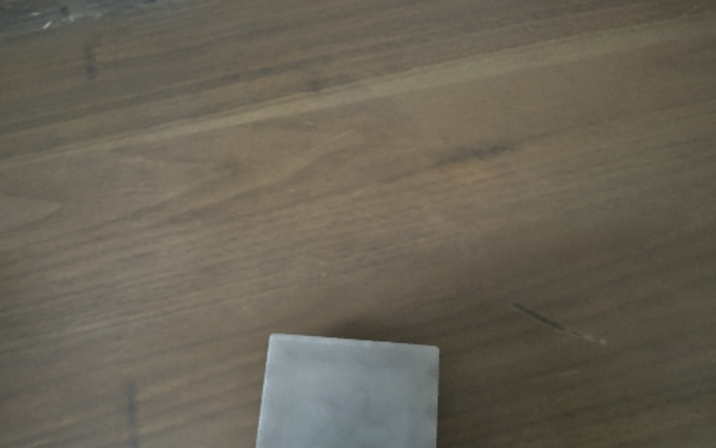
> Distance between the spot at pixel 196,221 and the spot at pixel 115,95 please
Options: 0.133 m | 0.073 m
0.073 m
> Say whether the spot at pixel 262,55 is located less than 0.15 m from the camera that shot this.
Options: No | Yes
No
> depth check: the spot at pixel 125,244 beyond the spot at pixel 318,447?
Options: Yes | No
Yes
